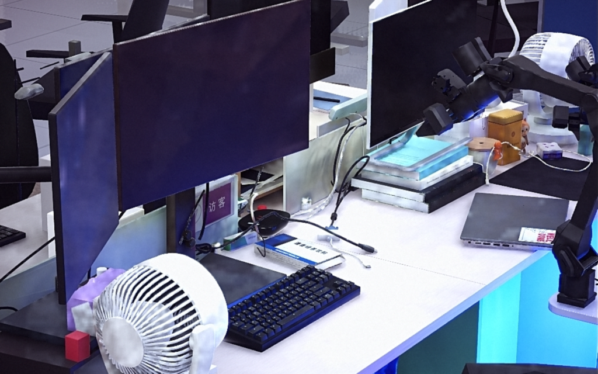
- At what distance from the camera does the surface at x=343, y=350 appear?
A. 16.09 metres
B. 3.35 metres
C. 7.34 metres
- B
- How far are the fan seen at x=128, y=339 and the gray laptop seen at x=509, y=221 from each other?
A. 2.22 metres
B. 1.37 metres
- B
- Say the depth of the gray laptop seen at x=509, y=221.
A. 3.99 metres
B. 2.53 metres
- A
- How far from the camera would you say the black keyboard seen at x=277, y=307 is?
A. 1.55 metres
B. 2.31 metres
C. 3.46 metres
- C
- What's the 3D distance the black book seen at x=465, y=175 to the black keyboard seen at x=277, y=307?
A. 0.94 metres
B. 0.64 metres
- A
